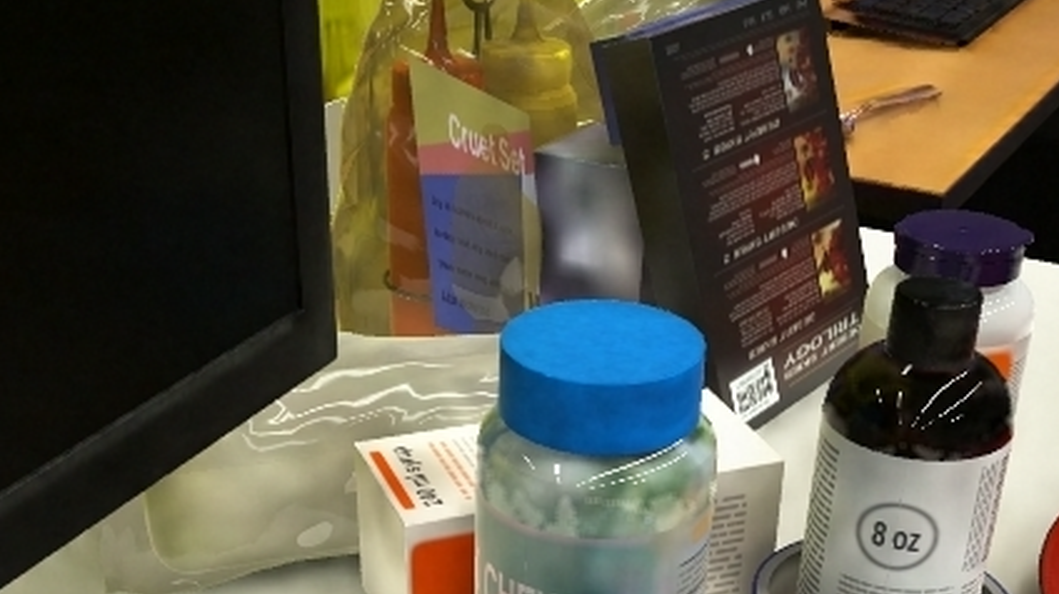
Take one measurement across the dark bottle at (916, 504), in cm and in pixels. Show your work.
Real span: about 5.7 cm
Opposite edges: (812, 490), (996, 516)
Span in the image = sqrt((996 - 812)^2 + (516 - 490)^2) = 186 px
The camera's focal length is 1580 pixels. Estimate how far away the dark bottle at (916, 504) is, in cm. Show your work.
Depth = focal length * real span / span in the image = 1580 * 5.7 / 186 = 48.4 cm
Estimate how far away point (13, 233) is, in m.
0.34
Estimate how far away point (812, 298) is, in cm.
72.0
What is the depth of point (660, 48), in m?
0.63
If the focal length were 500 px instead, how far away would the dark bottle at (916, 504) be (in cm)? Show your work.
Depth = focal length * real span / span in the image = 500 * 5.7 / 186 = 15.3 cm
